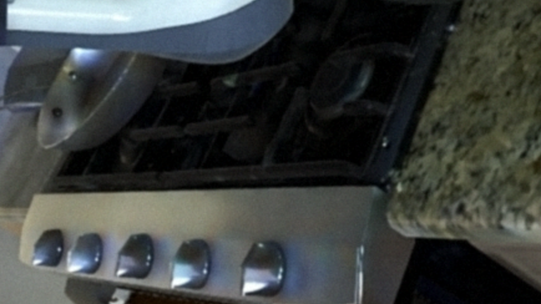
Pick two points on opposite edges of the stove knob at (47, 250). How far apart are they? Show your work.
Real span ≈ 4.4 cm
Edges: (47, 230), (47, 266)
Span in pixels = 266 - 230 = 36 px
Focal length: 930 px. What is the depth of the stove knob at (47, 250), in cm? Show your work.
Depth = focal length * real span / span in pixels = 930 * 4.4 / 36 = 113.7 cm
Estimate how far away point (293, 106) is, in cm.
88.7
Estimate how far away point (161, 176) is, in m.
1.013
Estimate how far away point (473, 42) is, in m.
0.770
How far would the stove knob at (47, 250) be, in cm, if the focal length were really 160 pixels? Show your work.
Depth = focal length * real span / span in pixels = 160 * 4.4 / 36 = 19.6 cm
